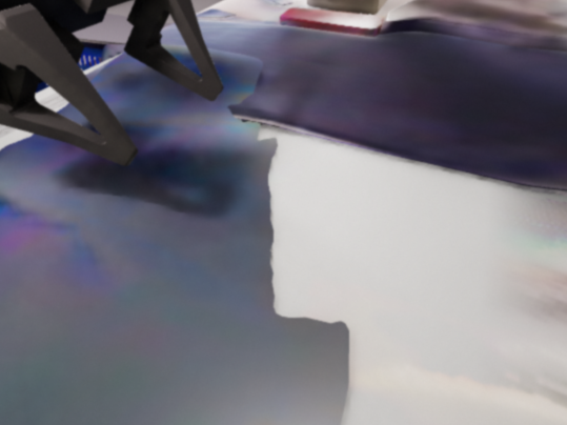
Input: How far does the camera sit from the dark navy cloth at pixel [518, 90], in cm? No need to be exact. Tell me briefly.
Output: 42cm, roughly.
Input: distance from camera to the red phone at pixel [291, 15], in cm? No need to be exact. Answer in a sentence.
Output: Its depth is about 59cm.
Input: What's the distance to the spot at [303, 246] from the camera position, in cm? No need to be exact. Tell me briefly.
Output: Around 25cm.
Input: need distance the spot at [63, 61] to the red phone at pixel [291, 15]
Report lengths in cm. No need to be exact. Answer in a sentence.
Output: I'd say 47cm.
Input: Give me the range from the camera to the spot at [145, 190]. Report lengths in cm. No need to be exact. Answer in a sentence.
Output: I'd estimate 27cm.
